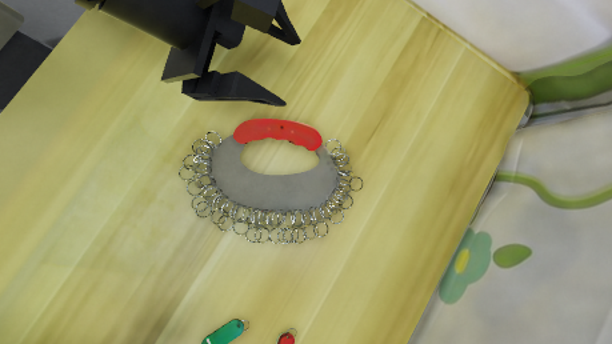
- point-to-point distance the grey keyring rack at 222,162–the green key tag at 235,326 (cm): 22
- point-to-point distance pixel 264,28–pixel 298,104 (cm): 26
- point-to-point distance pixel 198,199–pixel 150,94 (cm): 16
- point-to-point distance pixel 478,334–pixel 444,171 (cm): 22
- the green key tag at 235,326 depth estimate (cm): 43
